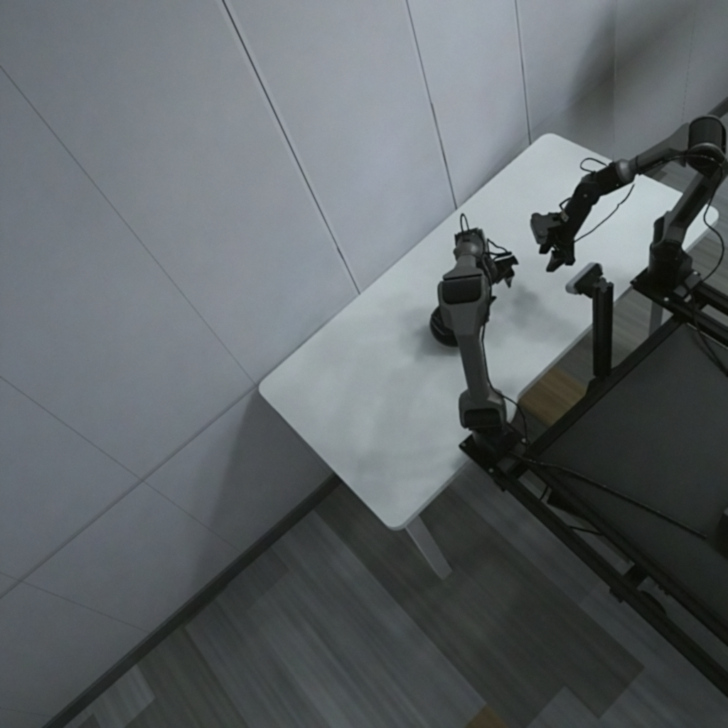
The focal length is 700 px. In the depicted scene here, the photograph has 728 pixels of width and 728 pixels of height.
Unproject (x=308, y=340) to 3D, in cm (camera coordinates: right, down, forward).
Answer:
(-16.1, -6.9, 201.2)

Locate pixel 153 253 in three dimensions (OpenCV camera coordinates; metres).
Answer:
(-0.456, -0.240, 1.515)

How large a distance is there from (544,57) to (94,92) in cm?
140.3

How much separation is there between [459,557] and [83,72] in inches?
69.91

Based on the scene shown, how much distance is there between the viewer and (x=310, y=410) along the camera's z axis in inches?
73.48

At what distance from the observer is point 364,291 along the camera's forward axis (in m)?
2.033

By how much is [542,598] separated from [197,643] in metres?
1.173

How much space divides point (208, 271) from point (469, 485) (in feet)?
4.109

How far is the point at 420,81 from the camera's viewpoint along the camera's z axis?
1.735 m

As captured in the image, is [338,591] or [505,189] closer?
[505,189]

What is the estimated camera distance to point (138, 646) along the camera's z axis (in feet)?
7.765

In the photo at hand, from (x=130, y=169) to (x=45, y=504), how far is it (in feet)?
2.910

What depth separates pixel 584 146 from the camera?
8.222 feet

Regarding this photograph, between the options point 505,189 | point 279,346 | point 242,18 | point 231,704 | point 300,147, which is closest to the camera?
point 242,18

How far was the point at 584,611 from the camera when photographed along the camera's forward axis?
2.118 meters

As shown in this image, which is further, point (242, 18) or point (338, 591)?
point (338, 591)

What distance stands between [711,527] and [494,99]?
1.294m

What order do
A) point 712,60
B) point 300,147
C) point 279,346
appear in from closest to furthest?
point 300,147
point 279,346
point 712,60

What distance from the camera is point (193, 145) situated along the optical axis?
1432 mm

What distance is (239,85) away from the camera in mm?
1423

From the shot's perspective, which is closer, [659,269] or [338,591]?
[659,269]

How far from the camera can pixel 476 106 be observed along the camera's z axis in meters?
1.968

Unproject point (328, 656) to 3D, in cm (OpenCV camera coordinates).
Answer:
(-11.4, 94.5, 225.5)
